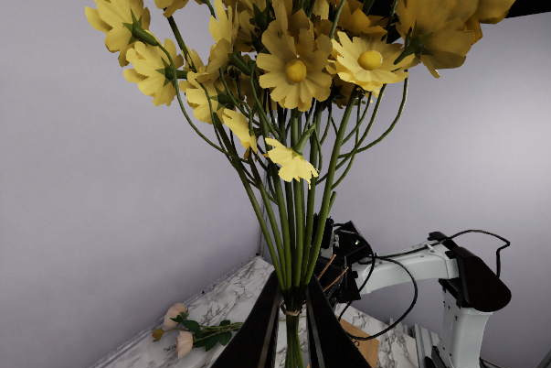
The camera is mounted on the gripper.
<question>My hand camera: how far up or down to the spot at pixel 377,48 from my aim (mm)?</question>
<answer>up by 100</answer>
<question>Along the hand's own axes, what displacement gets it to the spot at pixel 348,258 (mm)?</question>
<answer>right by 111, down by 186, forward by 186</answer>
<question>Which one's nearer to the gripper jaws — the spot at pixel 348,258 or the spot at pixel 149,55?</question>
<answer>spot at pixel 149,55</answer>
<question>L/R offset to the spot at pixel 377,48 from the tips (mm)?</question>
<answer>right by 26</answer>
